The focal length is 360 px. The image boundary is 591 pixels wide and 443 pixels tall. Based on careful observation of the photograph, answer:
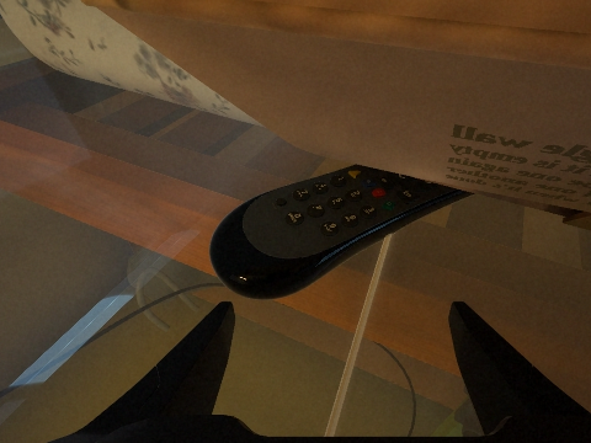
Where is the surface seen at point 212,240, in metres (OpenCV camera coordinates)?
(-0.036, 0.008, 0.163)

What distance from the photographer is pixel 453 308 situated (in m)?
0.126

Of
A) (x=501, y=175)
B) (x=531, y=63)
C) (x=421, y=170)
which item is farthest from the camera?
(x=421, y=170)

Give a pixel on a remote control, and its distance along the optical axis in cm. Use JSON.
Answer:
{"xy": [281, 240], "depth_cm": 15.5}

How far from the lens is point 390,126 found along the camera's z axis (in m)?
0.078

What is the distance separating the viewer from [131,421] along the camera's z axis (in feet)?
0.297

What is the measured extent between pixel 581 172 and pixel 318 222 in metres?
0.105

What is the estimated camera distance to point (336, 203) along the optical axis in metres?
0.168

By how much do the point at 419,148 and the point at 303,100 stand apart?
32 millimetres

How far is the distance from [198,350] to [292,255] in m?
0.053

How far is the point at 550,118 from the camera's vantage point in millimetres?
51

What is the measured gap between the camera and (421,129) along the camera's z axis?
7.4 centimetres

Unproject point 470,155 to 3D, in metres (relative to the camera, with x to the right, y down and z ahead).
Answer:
(0.042, -0.016, 0.081)

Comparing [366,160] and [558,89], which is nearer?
[558,89]

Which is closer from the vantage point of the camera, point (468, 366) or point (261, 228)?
point (468, 366)

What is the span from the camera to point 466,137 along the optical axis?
0.229 ft

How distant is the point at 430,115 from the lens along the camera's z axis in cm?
6.5

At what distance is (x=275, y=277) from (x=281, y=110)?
74 millimetres
